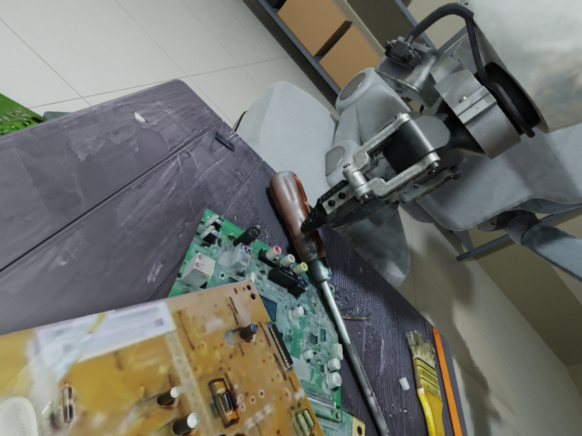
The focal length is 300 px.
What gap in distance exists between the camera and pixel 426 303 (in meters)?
1.414

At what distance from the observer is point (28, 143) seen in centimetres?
17.5

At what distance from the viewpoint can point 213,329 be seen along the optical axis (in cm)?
17.7

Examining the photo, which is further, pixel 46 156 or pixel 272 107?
pixel 272 107

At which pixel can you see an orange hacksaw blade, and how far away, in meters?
[438, 343], 0.401 meters

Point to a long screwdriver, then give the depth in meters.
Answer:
(295, 207), 0.285 meters

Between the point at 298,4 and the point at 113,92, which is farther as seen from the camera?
the point at 298,4

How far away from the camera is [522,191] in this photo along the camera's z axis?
48.7cm

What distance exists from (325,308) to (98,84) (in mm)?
797

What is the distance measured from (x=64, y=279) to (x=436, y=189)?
50.2cm

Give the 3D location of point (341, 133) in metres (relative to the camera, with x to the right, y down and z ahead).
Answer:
(0.136, -0.228, 0.810)

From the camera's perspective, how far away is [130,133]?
0.757ft

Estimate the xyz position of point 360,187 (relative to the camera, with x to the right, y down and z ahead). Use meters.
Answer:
(0.046, -0.020, 0.200)

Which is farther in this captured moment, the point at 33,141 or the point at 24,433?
the point at 33,141

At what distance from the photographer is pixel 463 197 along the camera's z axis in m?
0.504

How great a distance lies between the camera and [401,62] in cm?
20.4

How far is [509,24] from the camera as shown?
0.161 metres

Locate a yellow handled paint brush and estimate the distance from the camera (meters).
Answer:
[427,397], 0.303 meters

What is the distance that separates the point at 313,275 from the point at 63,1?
103.3 centimetres

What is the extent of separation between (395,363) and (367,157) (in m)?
0.229
